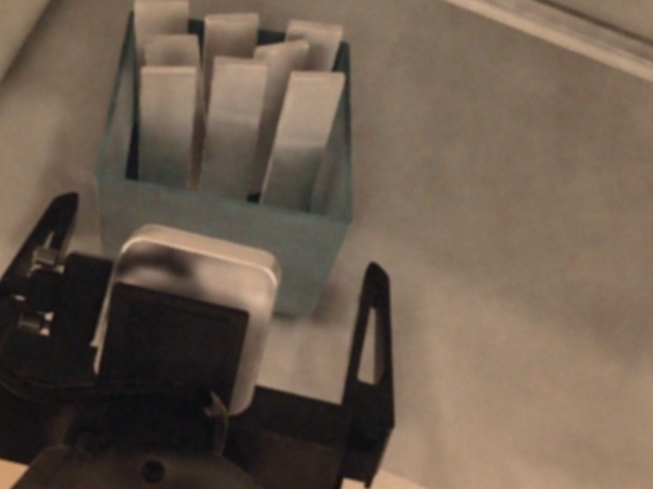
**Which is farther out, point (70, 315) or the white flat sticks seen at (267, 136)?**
The white flat sticks seen at (267, 136) is deeper.

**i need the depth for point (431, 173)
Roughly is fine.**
Looks like 67 centimeters.

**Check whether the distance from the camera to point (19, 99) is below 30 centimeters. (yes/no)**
No

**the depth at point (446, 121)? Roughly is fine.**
68 centimeters or so.

